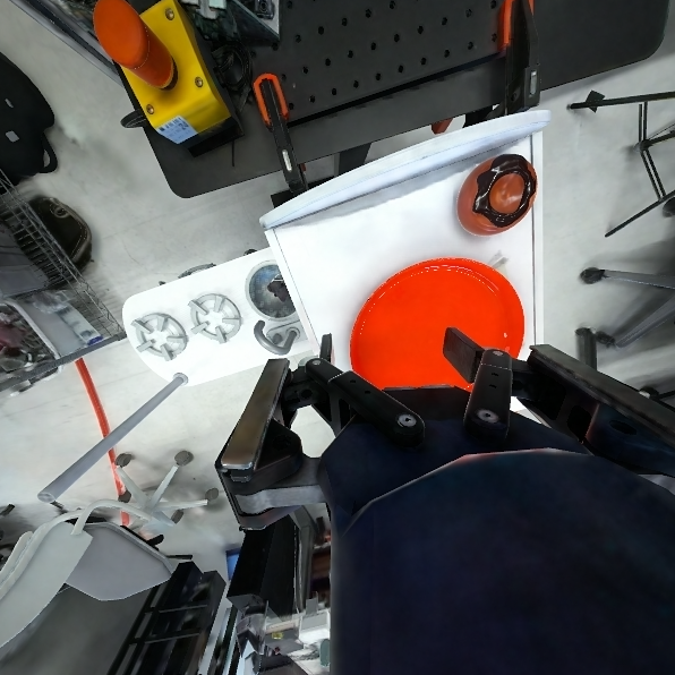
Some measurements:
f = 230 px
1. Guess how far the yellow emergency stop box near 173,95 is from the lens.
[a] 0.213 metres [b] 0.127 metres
a
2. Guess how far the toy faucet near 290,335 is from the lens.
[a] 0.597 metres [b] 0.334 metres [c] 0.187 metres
a
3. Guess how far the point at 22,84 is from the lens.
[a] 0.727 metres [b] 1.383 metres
a
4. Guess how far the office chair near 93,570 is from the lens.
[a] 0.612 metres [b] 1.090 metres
b
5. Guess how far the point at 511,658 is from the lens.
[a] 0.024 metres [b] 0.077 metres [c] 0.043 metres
a
